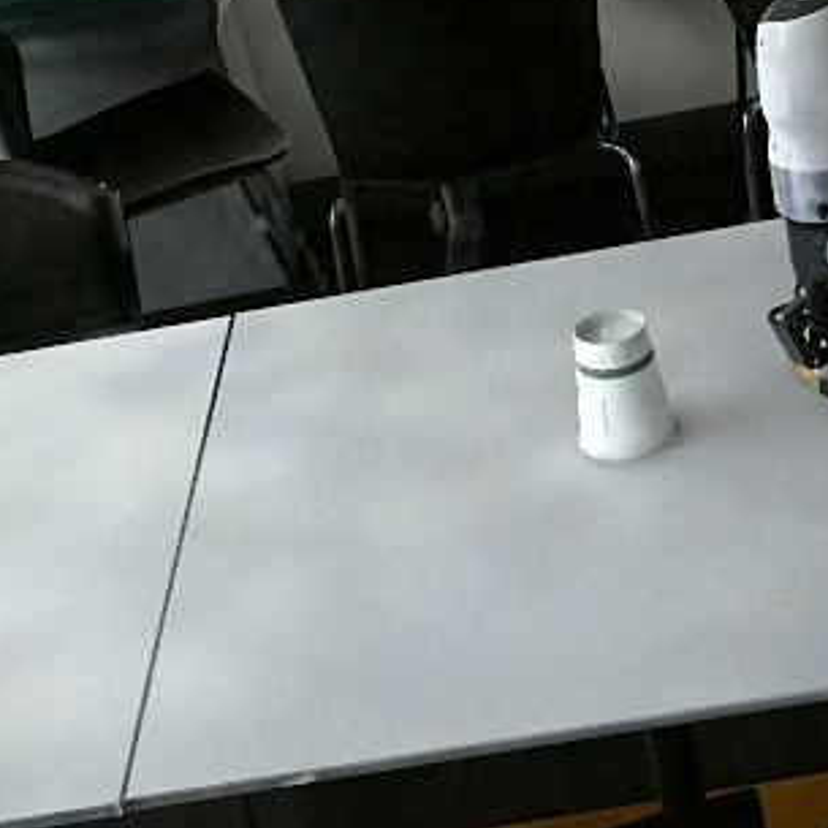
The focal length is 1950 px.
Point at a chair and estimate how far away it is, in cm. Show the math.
Location: (400, 28)
Opposite edges: (328, 140), (604, 81)
Apparent span = sqrt((604 - 328)^2 + (140 - 81)^2) = 282 px
Physical span: about 42.0 cm
Distance = focal length * physical span / apparent span = 1950 * 42.0 / 282 = 290.4 cm
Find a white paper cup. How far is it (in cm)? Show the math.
Location: (633, 381)
Opposite edges: (622, 309), (629, 461)
Apparent span = sqrt((629 - 622)^2 + (461 - 309)^2) = 152 px
Physical span: about 13.1 cm
Distance = focal length * physical span / apparent span = 1950 * 13.1 / 152 = 168.1 cm
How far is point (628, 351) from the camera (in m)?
1.64
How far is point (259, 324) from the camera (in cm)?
202.4
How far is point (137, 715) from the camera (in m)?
1.49
